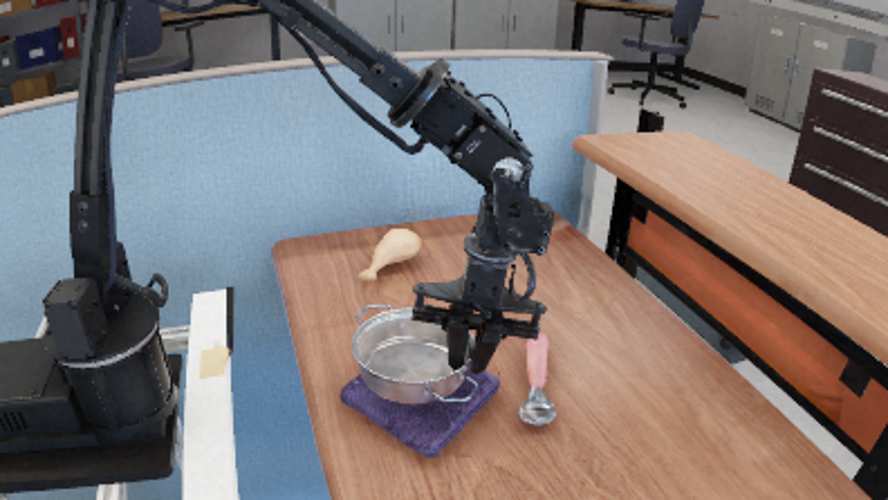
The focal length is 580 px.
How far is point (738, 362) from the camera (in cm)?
151.1
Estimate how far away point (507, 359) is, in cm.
53.3
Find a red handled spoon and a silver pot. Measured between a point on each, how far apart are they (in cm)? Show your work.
Red handled spoon: at (543, 413), depth ≈ 46.8 cm
Silver pot: at (393, 357), depth ≈ 47.9 cm
Difference in the image plane ≈ 13.4 cm
Depth difference = 47.9 - 46.8 = 1.1 cm
Total distance = √(difference in the image plane² + depth difference²) = √(13.4² + 1.1²) = 13.4 cm
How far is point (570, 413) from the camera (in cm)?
47.4
